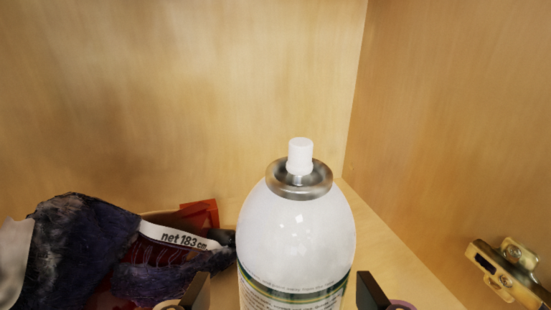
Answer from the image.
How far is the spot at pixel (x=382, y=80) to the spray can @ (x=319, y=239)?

26.5 centimetres

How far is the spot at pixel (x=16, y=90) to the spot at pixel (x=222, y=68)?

19.4 centimetres

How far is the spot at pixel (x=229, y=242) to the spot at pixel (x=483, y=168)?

24.0 centimetres

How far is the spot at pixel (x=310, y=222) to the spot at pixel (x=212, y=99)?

24.7 centimetres

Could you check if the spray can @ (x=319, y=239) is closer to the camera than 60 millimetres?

No

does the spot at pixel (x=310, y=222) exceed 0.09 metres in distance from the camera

Yes

